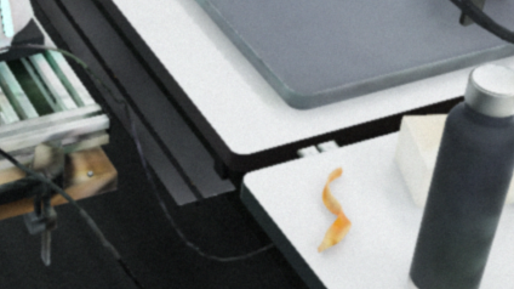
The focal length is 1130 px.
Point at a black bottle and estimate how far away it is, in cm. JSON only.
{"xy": [470, 197], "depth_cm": 105.7}
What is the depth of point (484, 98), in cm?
100.5
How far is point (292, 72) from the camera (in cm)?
146.2
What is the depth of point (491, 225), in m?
1.085
